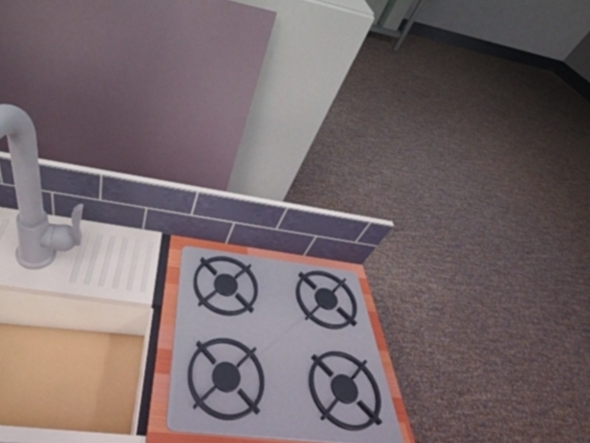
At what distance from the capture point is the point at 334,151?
6.207 ft

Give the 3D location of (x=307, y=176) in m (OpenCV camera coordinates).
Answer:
(0.041, -0.190, 1.696)

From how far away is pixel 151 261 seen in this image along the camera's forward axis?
54.5cm

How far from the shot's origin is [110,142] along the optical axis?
3.309 feet

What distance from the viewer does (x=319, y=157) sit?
5.968 ft

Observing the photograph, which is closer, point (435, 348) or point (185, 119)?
point (185, 119)

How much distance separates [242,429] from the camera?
0.452 metres

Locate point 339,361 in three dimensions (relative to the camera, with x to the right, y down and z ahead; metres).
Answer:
(0.052, 0.179, 0.556)

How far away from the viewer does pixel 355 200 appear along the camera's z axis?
1701 millimetres

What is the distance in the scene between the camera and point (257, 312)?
55.4 centimetres

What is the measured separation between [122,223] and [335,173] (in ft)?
4.291

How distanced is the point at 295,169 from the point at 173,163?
1.368 ft

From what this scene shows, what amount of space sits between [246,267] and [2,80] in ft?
2.642

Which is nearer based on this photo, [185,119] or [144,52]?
[144,52]

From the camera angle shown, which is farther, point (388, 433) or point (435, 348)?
point (435, 348)

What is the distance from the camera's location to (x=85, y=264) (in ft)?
1.646

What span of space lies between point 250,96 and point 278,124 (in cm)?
18.2
